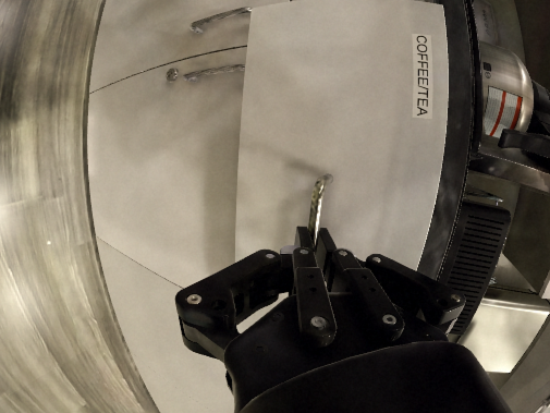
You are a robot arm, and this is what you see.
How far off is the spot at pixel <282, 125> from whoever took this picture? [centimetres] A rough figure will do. 18 centimetres
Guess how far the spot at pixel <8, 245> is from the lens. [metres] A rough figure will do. 0.34 metres
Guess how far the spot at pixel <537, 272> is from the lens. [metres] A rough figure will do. 0.37 metres
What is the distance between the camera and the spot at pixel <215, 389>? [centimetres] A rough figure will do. 48 centimetres
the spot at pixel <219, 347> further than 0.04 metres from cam yep
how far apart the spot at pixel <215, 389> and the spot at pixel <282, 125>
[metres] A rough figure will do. 0.62 metres
